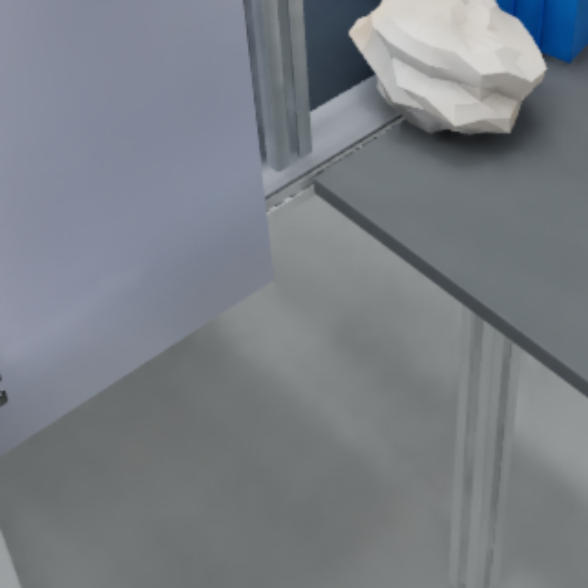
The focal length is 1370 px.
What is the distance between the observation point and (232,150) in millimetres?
790

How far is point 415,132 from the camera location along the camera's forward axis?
2.870 ft

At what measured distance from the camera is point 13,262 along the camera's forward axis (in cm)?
72.4

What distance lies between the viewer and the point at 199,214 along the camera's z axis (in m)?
0.804

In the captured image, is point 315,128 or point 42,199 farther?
point 315,128

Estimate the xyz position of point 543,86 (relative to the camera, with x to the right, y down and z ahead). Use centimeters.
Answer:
(16.6, -13.8, 90.1)

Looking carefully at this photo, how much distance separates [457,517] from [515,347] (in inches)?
10.80

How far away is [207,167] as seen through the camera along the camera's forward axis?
0.783m

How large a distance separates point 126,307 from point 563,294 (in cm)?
25.2

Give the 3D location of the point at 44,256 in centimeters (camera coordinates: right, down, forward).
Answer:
(-13.2, -2.0, 73.7)

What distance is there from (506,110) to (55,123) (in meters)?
0.291

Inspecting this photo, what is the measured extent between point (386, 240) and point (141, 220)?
0.149 meters

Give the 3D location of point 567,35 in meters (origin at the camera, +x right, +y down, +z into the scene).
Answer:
(0.182, -0.172, 0.899)

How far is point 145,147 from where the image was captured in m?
0.739

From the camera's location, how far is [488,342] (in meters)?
1.174

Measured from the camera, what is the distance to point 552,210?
0.822 metres

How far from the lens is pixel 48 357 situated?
78.7 centimetres

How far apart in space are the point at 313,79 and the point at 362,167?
3.66 inches

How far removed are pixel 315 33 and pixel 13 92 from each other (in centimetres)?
33.8
